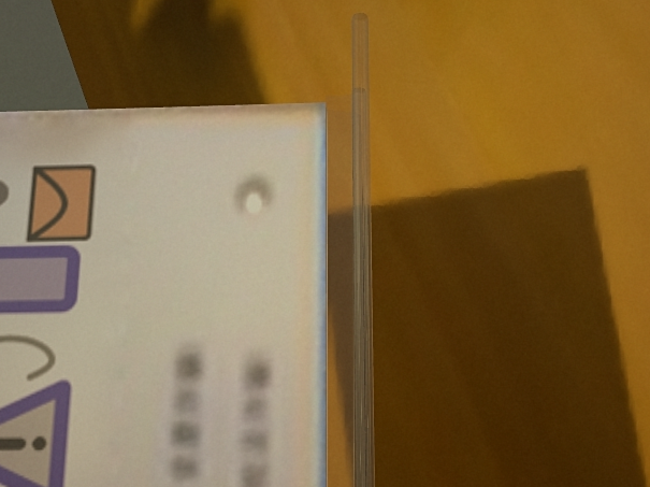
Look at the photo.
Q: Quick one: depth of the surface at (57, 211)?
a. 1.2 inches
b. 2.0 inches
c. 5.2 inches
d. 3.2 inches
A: c.
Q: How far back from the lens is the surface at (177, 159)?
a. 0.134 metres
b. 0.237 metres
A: a.
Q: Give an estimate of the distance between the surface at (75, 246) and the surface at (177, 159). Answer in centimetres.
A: 1.9 centimetres.
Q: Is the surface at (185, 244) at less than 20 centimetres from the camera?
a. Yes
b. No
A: a.
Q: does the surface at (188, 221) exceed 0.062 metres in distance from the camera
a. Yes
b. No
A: a.
